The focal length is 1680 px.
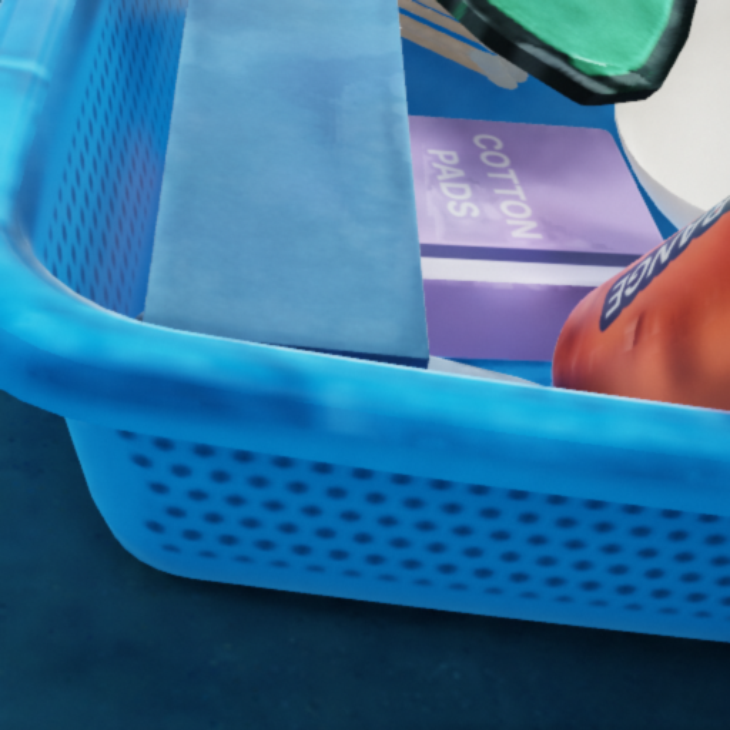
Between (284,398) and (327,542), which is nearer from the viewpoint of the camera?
(284,398)

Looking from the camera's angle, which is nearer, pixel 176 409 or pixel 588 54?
pixel 176 409

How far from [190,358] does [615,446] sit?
0.223ft

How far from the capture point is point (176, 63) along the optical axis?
47.9cm

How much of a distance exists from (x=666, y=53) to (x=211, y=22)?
130mm

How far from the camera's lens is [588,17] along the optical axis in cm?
44.3

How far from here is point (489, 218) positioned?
0.414 metres

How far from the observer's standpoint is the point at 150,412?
0.258 metres

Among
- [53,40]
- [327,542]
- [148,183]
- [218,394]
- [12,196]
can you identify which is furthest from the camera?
[148,183]

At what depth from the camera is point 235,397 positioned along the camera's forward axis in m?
0.258

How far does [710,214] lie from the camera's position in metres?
0.315

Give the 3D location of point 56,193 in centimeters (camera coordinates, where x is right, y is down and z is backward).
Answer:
(-5.9, -3.3, -32.2)

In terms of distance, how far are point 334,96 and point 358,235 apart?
5.7 cm

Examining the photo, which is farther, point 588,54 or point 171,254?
point 588,54

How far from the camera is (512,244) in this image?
1.333ft

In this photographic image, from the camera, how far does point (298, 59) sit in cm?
38.2

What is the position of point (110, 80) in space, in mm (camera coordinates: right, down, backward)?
(-59, -66, -386)

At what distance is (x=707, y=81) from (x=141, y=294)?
0.649 feet

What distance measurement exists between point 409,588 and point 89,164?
0.113 meters

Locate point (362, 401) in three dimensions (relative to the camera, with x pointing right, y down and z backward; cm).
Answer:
(0.0, 0.6, -26.0)

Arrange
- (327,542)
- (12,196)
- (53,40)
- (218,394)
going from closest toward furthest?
(218,394) → (12,196) → (327,542) → (53,40)

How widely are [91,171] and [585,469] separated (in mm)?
145

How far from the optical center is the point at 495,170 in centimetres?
43.4
